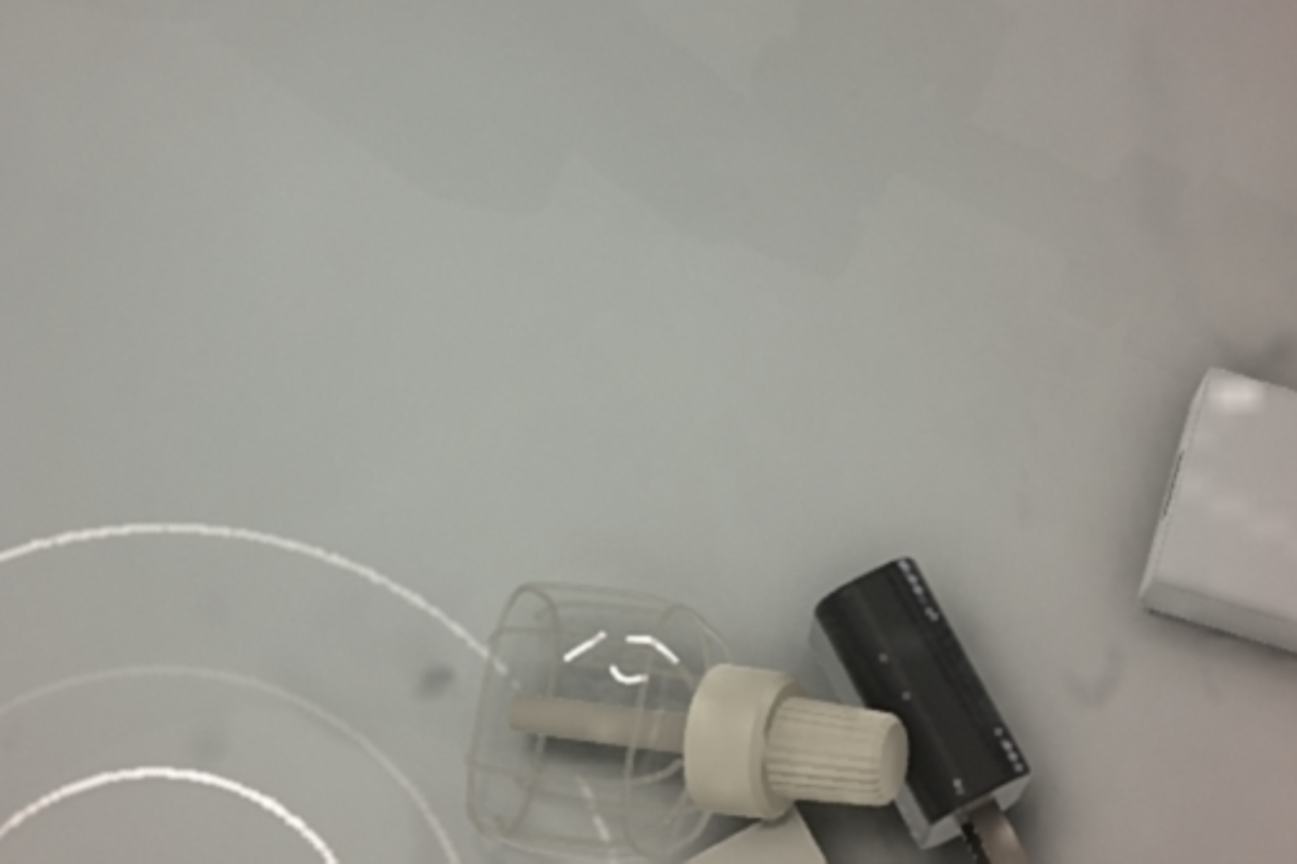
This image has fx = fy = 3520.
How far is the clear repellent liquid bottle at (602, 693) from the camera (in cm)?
60.2
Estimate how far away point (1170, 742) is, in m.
0.628
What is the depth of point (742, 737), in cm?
58.5
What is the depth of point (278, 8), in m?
0.672
